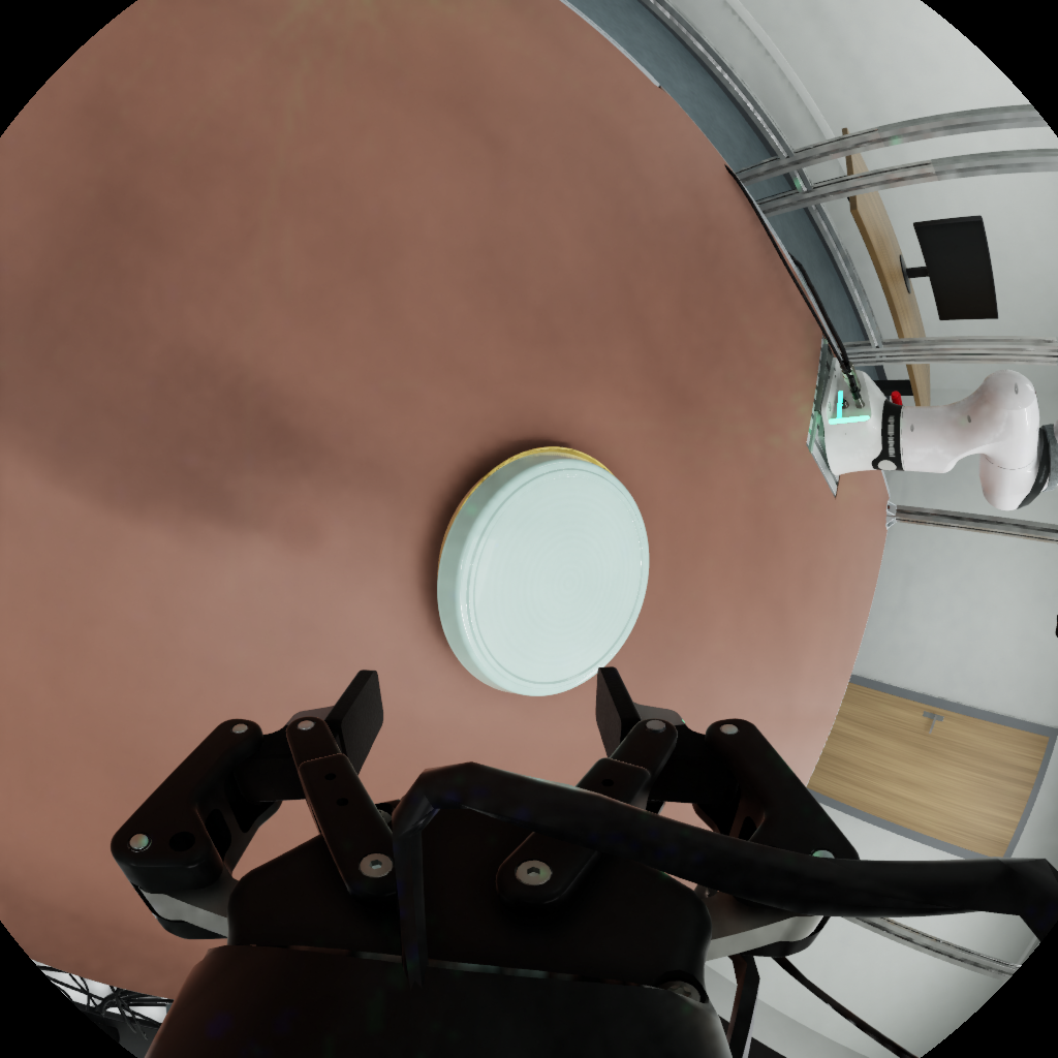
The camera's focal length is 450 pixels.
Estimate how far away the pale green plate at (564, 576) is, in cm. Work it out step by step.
Actual span ~ 17.0 cm
Edge pixels: (504, 691), (582, 457)
Apparent span = sqrt((582 - 504)**2 + (691 - 457)**2) = 247 px
Depth = focal length * actual span / apparent span = 450 * 17.0 / 247 = 31.0 cm
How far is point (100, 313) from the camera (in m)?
0.157
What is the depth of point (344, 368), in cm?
25.2
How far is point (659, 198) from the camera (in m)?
0.389
